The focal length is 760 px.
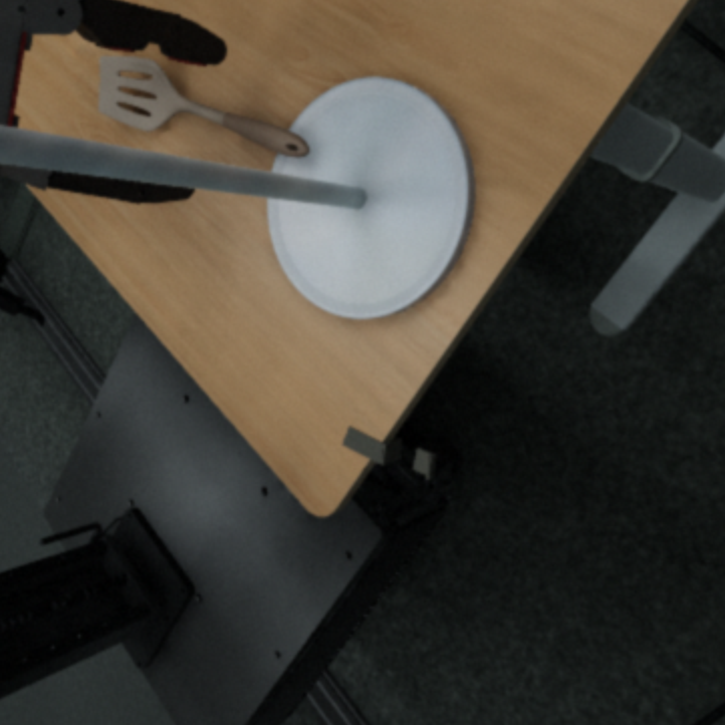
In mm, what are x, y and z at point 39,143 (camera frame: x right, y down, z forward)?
(-167, -113, 371)

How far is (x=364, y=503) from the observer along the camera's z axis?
955mm

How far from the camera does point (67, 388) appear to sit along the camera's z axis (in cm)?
195.2

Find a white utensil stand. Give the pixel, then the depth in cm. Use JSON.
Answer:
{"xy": [346, 217], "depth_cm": 66.2}

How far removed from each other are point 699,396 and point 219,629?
0.75m

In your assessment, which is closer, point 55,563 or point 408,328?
point 408,328

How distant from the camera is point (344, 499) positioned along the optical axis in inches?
27.99

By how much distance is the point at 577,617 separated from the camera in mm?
1245

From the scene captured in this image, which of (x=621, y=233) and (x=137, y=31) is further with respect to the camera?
(x=621, y=233)

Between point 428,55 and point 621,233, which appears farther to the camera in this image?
point 621,233

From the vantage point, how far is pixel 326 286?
683 mm

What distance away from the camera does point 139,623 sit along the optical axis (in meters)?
1.09

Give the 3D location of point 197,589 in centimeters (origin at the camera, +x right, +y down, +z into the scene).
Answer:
(-24.2, 32.7, 112.0)

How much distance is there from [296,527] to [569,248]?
589 millimetres

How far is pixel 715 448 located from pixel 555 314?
0.937ft

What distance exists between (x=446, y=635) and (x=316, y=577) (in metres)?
0.48

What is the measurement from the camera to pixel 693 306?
110.3 centimetres

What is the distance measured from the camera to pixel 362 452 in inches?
27.12

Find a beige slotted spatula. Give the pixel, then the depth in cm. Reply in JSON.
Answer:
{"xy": [272, 139], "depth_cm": 67.6}
